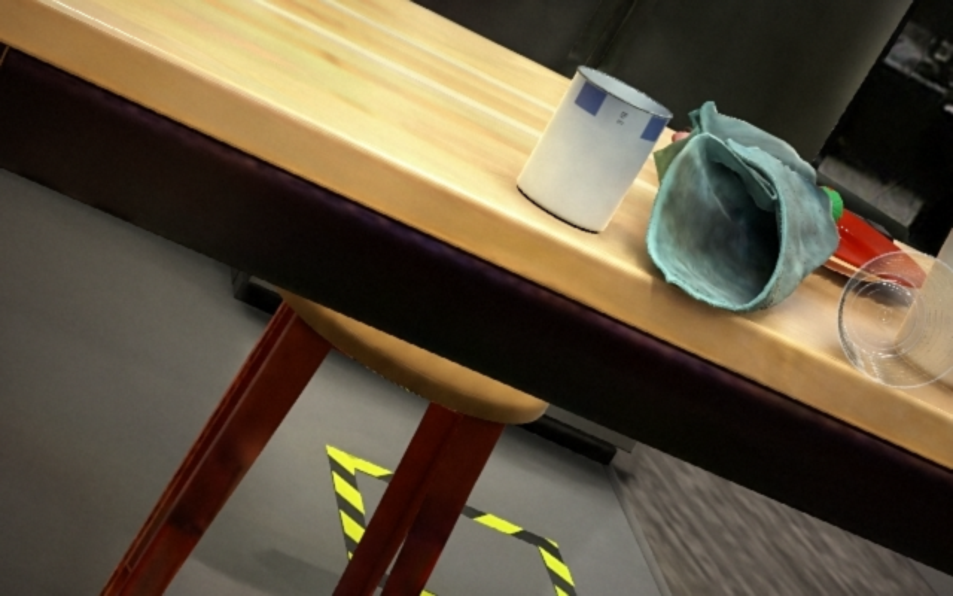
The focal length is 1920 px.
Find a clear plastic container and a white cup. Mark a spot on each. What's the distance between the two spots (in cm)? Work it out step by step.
Clear plastic container: at (922, 349), depth: about 139.6 cm
White cup: at (582, 164), depth: about 128.8 cm
Gap across the image: about 28.3 cm
Depth gap = 139.6 - 128.8 = 10.8 cm
Straight-line distance = sqrt(gap across the image^2 + depth gap^2) = sqrt(28.3^2 + 10.8^2) = 30.3 cm
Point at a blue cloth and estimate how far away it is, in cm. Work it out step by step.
Pixel: (706, 210)
Opposite edges: (664, 149), (799, 284)
Size in pixels = sqrt((799 - 664)^2 + (284 - 149)^2) = 191 px
Physical size: about 14.7 cm
Depth = focal length * physical size / size in pixels = 1920 * 14.7 / 191 = 147.8 cm
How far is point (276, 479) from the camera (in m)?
3.18
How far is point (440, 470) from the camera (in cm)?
198.5
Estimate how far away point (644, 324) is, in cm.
130.1
